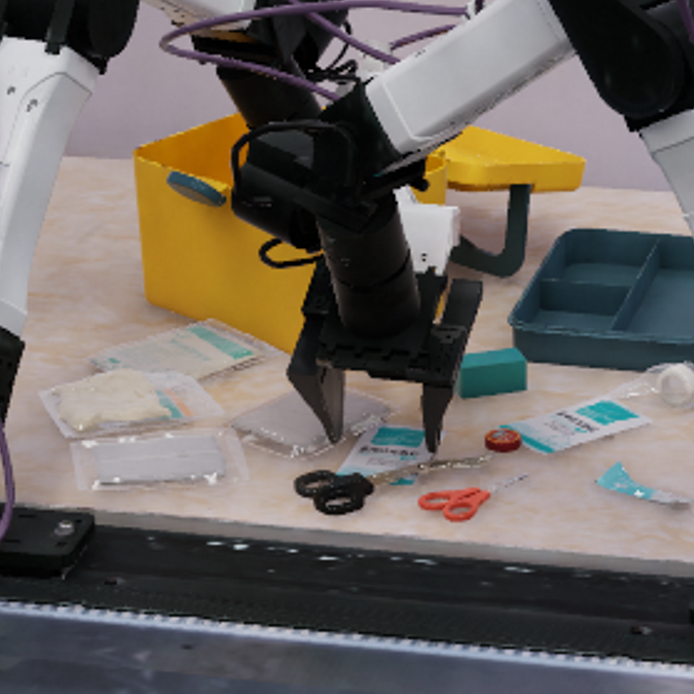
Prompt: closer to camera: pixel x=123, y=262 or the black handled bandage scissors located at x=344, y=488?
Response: the black handled bandage scissors located at x=344, y=488

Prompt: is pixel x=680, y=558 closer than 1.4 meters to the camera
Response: no

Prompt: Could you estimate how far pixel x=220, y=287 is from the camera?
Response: 2.71 meters

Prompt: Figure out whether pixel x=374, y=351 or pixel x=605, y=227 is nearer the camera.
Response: pixel x=374, y=351

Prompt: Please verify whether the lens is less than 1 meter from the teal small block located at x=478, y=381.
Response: no

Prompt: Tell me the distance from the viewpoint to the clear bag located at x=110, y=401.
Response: 2.57 meters

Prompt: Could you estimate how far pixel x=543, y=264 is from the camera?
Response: 2.75 meters

